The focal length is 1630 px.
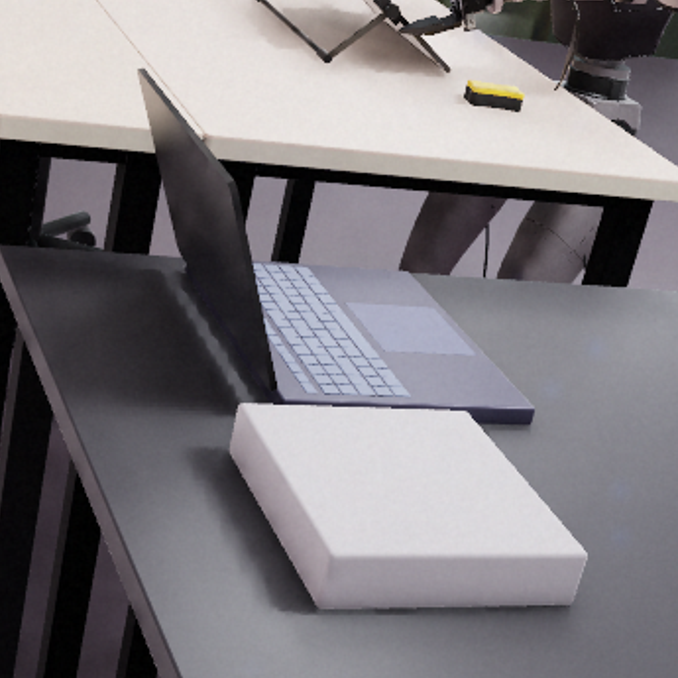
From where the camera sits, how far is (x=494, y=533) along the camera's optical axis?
114.8 centimetres

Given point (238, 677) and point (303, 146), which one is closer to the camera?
point (238, 677)

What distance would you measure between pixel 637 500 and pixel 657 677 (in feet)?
0.874

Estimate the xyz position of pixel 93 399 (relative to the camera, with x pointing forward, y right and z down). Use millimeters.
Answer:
(1310, -198, 49)

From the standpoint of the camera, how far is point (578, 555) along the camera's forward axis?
1.149 m

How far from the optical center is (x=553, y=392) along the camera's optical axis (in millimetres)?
1525

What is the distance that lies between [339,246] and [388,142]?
2.020 metres

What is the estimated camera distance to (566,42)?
2369 mm

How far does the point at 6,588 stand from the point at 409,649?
28.46 inches

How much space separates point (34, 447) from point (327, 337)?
34.1cm

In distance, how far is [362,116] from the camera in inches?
70.68

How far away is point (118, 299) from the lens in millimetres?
1509

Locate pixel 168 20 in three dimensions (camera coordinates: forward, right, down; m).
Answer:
(2.018, -0.211, -0.392)

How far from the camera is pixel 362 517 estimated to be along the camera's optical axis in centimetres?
112.9

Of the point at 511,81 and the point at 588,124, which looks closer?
the point at 588,124

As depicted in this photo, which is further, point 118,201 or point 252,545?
point 118,201

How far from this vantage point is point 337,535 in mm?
1098

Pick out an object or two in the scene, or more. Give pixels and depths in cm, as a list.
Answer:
- whiteboard (384, 14): 198.3 cm
- white box (429, 521): 114.4 cm
